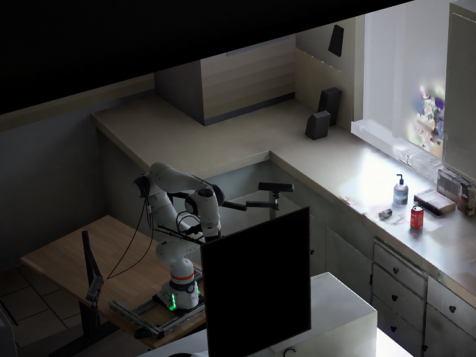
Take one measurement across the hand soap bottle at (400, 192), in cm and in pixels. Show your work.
Real span ≈ 17.9 cm
Edges: (400, 174), (400, 206)
Span in the image = 206 - 174 = 32 px
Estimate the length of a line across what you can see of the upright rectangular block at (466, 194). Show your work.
Real span ≈ 16.9 cm
Edges: (465, 213), (468, 182)
Span in the image = sqrt((468 - 465)^2 + (213 - 182)^2) = 31 px
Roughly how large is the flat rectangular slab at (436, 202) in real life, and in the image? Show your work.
Real span ≈ 21.2 cm
Edges: (418, 192), (451, 211)
Span in the image = sqrt((451 - 418)^2 + (211 - 192)^2) = 38 px
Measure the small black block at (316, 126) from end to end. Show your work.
Real span ≈ 17.7 cm
Edges: (315, 140), (319, 112)
Span in the image = sqrt((319 - 315)^2 + (140 - 112)^2) = 28 px
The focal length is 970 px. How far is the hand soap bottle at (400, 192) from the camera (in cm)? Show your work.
Depth = focal length * real span / span in the image = 970 * 17.9 / 32 = 542.6 cm
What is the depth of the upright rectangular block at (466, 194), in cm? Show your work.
Depth = focal length * real span / span in the image = 970 * 16.9 / 31 = 528.8 cm
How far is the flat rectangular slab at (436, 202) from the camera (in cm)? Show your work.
Depth = focal length * real span / span in the image = 970 * 21.2 / 38 = 541.2 cm
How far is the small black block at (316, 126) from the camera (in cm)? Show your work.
Depth = focal length * real span / span in the image = 970 * 17.7 / 28 = 613.2 cm
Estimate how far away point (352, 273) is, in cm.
549.4
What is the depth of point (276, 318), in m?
3.755
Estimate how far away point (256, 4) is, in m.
3.355
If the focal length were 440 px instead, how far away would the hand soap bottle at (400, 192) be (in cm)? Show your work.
Depth = focal length * real span / span in the image = 440 * 17.9 / 32 = 246.1 cm
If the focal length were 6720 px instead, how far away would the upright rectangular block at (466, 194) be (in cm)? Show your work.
Depth = focal length * real span / span in the image = 6720 * 16.9 / 31 = 3663.5 cm
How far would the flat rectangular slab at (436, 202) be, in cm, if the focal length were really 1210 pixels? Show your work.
Depth = focal length * real span / span in the image = 1210 * 21.2 / 38 = 675.1 cm
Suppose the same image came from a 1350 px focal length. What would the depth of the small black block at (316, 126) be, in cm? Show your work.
Depth = focal length * real span / span in the image = 1350 * 17.7 / 28 = 853.4 cm
